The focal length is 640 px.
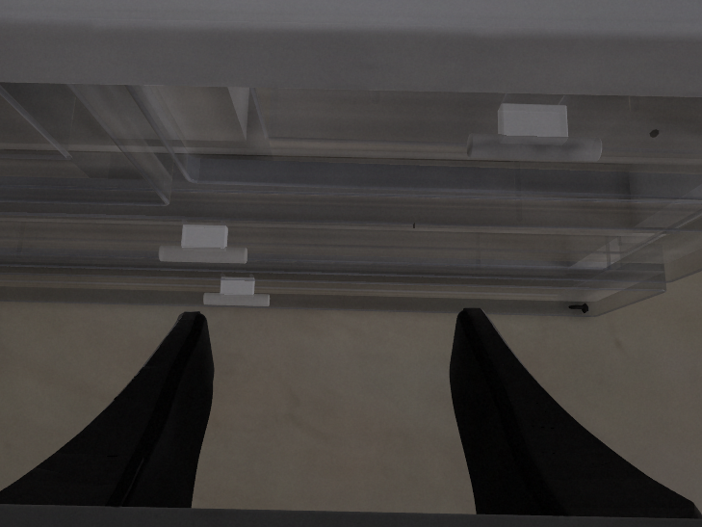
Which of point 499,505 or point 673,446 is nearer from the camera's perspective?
point 499,505

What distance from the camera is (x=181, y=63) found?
0.319 ft

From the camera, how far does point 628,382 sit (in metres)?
0.311

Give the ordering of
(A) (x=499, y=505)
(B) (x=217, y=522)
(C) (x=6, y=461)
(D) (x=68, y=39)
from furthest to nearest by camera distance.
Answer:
1. (C) (x=6, y=461)
2. (A) (x=499, y=505)
3. (D) (x=68, y=39)
4. (B) (x=217, y=522)

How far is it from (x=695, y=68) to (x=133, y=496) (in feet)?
0.350

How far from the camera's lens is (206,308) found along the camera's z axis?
315 millimetres

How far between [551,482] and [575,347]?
23.0 cm

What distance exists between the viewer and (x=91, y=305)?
31.4cm

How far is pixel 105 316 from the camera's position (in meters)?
0.313

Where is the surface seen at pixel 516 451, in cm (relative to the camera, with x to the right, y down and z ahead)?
(2.7, 3.1, 10.7)

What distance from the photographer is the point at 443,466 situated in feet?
0.985

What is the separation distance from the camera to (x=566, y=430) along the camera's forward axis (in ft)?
0.366

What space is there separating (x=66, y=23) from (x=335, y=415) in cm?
24.3

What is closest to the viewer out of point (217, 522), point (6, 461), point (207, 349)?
point (217, 522)

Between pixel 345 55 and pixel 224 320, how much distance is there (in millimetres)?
235

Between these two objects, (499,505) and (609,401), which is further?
(609,401)

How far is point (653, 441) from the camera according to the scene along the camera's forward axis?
1.000 ft

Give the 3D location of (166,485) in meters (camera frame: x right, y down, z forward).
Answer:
(-0.034, 0.040, 0.116)

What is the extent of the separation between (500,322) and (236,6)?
0.254 meters

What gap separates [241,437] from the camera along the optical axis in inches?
11.86

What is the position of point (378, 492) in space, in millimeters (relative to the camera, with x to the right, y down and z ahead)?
(13, 106, 297)

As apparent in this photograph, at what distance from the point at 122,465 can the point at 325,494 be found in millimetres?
210

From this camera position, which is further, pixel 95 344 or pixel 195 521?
pixel 95 344
